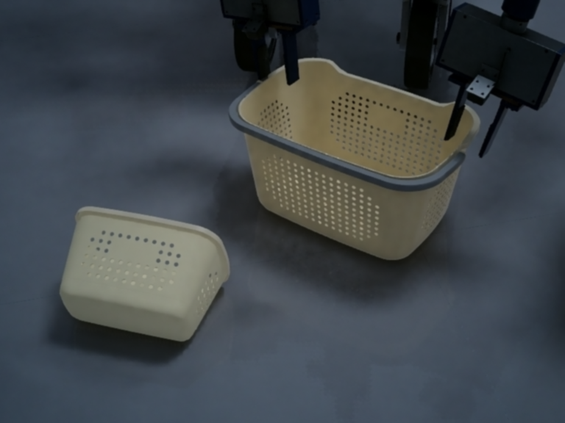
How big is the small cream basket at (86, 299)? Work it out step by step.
Actual size: about 20.6 cm
Opposite edges: (67, 257), (218, 289)
Size in pixels = sqrt((218 - 67)^2 + (289 - 257)^2) = 154 px
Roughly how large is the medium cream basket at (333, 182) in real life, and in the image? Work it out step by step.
Actual size: about 35.1 cm
Opposite edges: (231, 104), (452, 193)
Size in pixels = sqrt((452 - 231)^2 + (193 - 104)^2) = 238 px
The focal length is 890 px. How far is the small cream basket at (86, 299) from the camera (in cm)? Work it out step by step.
Distance = focal length * actual size / size in pixels = 890 * 20.6 / 154 = 119.1 cm
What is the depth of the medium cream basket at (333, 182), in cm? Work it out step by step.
Distance = focal length * actual size / size in pixels = 890 * 35.1 / 238 = 131.3 cm
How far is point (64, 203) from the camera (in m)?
1.440
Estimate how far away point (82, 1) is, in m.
2.007
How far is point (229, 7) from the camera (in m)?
1.359
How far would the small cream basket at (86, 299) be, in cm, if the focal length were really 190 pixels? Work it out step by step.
Distance = focal length * actual size / size in pixels = 190 * 20.6 / 154 = 25.4 cm
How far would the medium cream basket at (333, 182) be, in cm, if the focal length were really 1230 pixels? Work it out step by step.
Distance = focal length * actual size / size in pixels = 1230 * 35.1 / 238 = 181.4 cm
